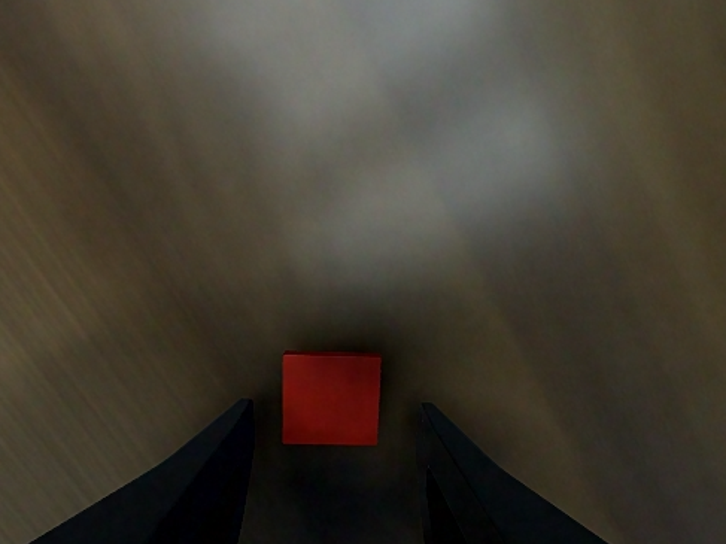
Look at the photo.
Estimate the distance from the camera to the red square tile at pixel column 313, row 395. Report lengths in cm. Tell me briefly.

Around 12.4 cm.

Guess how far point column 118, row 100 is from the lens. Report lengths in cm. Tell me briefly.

About 11.0 cm from the camera.

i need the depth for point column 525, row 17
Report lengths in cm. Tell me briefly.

It's 10.9 cm away.

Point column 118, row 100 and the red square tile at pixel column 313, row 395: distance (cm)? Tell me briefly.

roughly 8.7 cm

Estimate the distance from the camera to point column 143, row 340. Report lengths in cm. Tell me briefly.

Approximately 12.3 cm.

